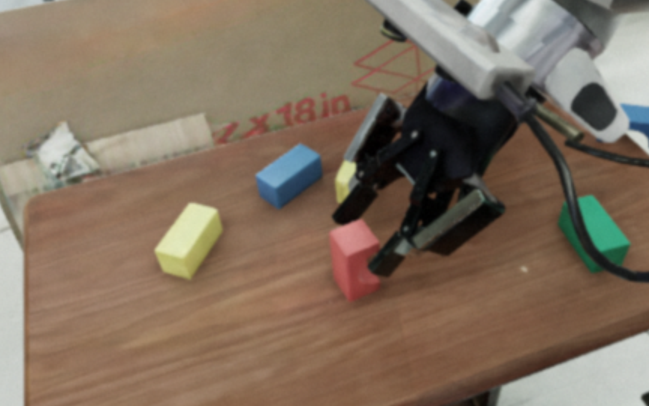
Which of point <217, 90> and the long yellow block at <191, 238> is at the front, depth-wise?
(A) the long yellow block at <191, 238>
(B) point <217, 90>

(A)

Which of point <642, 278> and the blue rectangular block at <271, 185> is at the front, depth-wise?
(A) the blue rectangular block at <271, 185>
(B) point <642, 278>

(B)

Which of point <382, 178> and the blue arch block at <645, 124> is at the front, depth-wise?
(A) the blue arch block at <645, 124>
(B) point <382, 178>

(B)

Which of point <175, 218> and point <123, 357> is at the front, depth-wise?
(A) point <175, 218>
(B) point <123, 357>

(B)

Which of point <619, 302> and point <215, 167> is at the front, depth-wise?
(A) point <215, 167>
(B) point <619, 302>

(B)

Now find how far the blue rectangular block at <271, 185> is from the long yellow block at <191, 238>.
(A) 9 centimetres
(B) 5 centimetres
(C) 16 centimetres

(A)

